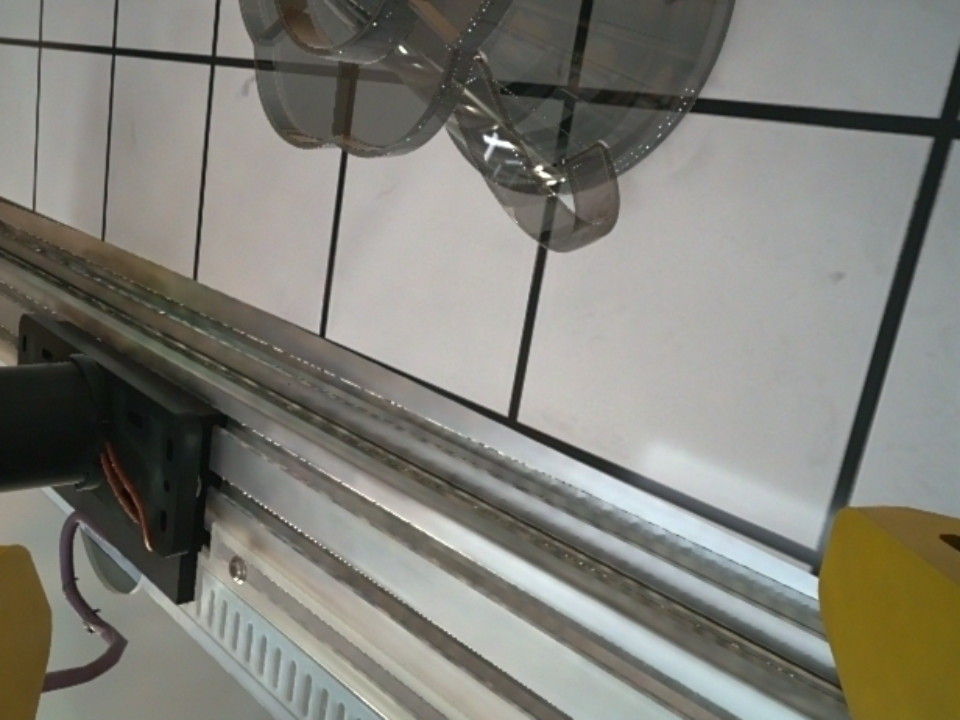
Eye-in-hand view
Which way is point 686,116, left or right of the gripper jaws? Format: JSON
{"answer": "right"}
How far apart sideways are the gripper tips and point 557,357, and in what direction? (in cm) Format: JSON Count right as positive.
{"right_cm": 4.8}
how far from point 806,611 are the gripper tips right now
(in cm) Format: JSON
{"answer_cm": 20.0}
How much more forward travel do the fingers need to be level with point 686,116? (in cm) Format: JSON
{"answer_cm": 16.8}
